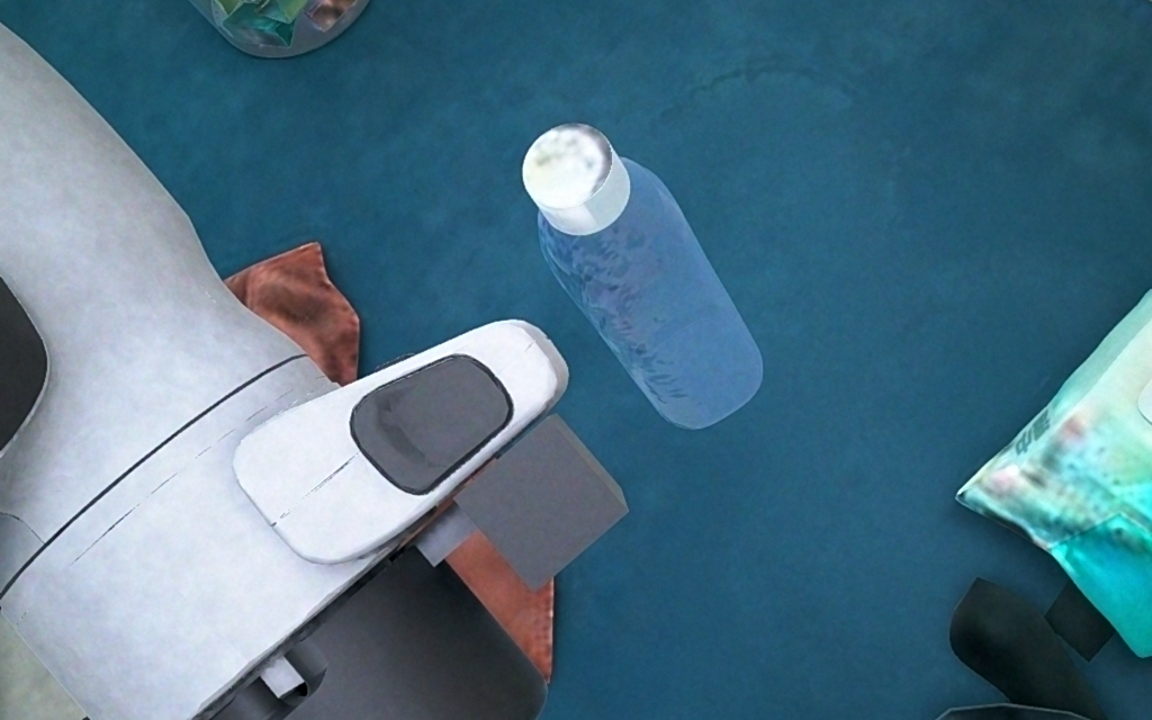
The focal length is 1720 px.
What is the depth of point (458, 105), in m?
0.803
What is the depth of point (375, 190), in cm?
80.0
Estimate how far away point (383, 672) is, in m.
0.356
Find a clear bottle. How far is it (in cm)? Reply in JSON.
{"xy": [700, 362], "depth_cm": 65.0}
